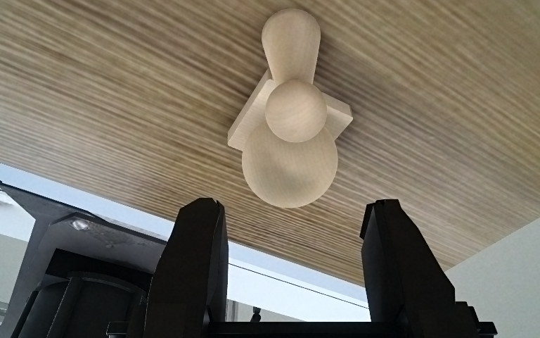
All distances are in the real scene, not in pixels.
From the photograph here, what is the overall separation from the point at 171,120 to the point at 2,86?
77 mm

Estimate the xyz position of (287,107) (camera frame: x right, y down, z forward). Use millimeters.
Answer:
(5, -19, 123)

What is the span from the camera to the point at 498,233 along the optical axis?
266 mm

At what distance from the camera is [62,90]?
0.188 m

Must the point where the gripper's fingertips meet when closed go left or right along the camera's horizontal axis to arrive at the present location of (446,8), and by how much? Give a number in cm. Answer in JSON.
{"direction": "right", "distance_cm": 6.0}

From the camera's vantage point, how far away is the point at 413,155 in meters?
0.216

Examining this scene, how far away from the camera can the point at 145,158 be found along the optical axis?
218mm

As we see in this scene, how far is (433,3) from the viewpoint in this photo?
0.158 metres

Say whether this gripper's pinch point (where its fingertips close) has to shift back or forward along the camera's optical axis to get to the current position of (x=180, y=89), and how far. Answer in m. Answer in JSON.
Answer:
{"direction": "forward", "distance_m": 0.049}

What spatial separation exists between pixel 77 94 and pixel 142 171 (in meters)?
0.055

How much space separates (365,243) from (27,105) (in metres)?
0.168

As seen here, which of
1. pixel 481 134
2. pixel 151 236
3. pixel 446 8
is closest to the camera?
pixel 446 8

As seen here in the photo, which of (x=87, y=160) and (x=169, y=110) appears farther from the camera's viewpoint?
(x=87, y=160)

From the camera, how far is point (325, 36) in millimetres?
168

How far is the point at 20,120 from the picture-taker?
7.89 inches

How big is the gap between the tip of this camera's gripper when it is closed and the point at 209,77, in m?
0.082

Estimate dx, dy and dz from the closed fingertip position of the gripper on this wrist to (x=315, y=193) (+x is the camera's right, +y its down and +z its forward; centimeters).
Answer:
(1.0, -0.7, 3.0)

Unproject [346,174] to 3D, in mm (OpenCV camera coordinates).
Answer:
(43, 3, 227)

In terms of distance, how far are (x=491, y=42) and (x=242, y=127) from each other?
0.112 meters

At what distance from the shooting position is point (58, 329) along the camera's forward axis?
0.255 metres

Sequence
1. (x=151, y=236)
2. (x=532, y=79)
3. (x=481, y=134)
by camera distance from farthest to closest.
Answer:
(x=151, y=236) > (x=481, y=134) > (x=532, y=79)

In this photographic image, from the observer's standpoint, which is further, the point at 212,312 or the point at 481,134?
the point at 481,134

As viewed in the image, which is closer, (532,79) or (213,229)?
(213,229)

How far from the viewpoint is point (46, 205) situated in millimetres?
264

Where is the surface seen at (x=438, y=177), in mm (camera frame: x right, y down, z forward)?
(95, 5, 228)

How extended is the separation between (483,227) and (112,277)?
0.834 feet
